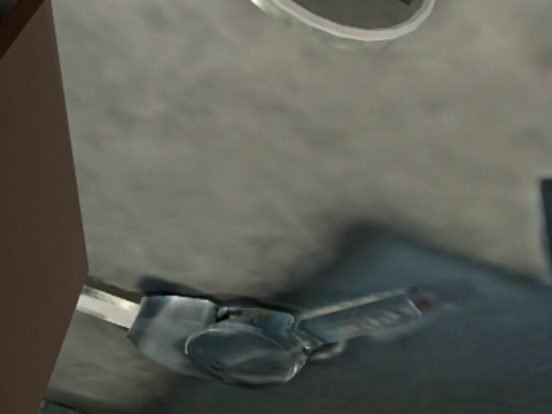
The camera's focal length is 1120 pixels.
Of the spot at pixel 0,58 and the spot at pixel 265,329, is the latter farther from the camera? Answer in JSON. -> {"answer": true}
Camera-to-spot at pixel 376,321 range (metres)? Answer in JSON. -> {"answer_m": 0.211}
0.4 m — is the keys near 223,339 closer than that to the camera? Answer in JSON. -> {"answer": true}
Guess how far the spot at pixel 331,317 is from the lens. (in metres) Answer in JSON. -> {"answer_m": 0.214}
What's the z-distance of the spot at pixel 284,316 from the camera (metres)? Answer in JSON. -> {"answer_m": 0.221}
Give me the depth of the spot at pixel 164,347. (in metres) Answer in JSON. -> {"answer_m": 0.231}
Range to the spot at pixel 216,336 (metres)? Answer in JSON. -> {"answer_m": 0.223}
